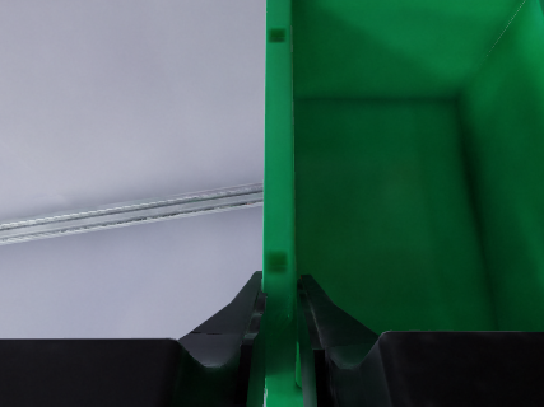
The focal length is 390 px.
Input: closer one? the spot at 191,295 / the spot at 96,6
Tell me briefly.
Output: Going with the spot at 96,6.
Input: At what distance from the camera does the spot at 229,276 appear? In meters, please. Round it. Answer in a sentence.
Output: That's 0.67 meters.
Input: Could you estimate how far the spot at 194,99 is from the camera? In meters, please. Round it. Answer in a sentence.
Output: The camera is 0.49 meters from the spot at 194,99.
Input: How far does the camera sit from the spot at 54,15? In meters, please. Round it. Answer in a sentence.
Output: I'd say 0.37 meters.
